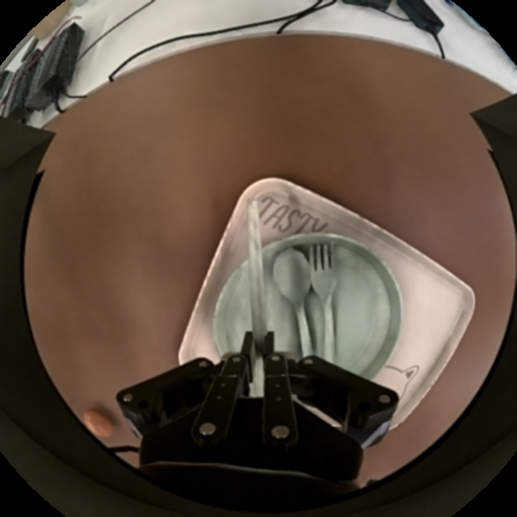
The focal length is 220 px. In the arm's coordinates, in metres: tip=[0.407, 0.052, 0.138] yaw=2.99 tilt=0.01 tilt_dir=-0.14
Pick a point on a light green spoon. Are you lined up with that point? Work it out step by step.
Light green spoon: pixel (291, 281)
Spot straight below the gripper: (263, 321)
Error right in the image ≈ 0.027 m
Error up in the image ≈ 0.039 m
Image right, in the arm's axes = (cos(yaw), sin(yaw)) = (cos(2.99), sin(2.99)) = (-0.989, 0.151)
Image up, in the arm's axes = (-sin(yaw), cos(yaw)) = (-0.151, -0.989)
Move = error right × image right + error up × image up = 0.027 × (-0.989, 0.151) + 0.039 × (-0.151, -0.989) = (-0.033, -0.034) m
Goal = tip + move = (0.407, 0.052) + (-0.033, -0.034) = (0.374, 0.018) m
Distance to move = √((-0.033)² + (-0.034)²) = 0.047 m
Lined up (within 0.02 m)? 0.047 ≥ 0.02, so no
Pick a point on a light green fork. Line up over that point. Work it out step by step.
Light green fork: pixel (324, 281)
Spot straight below the gripper: (263, 321)
Error right in the image ≈ 0.058 m
Error up in the image ≈ 0.037 m
Image right, in the arm's axes = (cos(yaw), sin(yaw)) = (cos(2.99), sin(2.99)) = (-0.989, 0.151)
Image up, in the arm's axes = (-sin(yaw), cos(yaw)) = (-0.151, -0.989)
Move = error right × image right + error up × image up = 0.058 × (-0.989, 0.151) + 0.037 × (-0.151, -0.989) = (-0.063, -0.028) m
Goal = tip + move = (0.407, 0.052) + (-0.063, -0.028) = (0.344, 0.024) m
Distance to move = √((-0.063)² + (-0.028)²) = 0.069 m
Lined up before moving (within 0.02 m)? 0.069 ≥ 0.02, so no
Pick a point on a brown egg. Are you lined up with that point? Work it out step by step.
Brown egg: pixel (92, 421)
Spot straight below the gripper: (263, 321)
Error right in the image ≈ -0.284 m
Error up in the image ≈ -0.190 m
Image right, in the arm's axes = (cos(yaw), sin(yaw)) = (cos(2.99), sin(2.99)) = (-0.989, 0.151)
Image up, in the arm's axes = (-sin(yaw), cos(yaw)) = (-0.151, -0.989)
Move = error right × image right + error up × image up = -0.284 × (-0.989, 0.151) + (-0.190) × (-0.151, -0.989) = (0.310, 0.145) m
Goal = tip + move = (0.407, 0.052) + (0.310, 0.145) = (0.717, 0.197) m
Distance to move = √(0.310² + 0.145²) = 0.342 m
Lined up (within 0.02 m)? 0.342 ≥ 0.02, so no
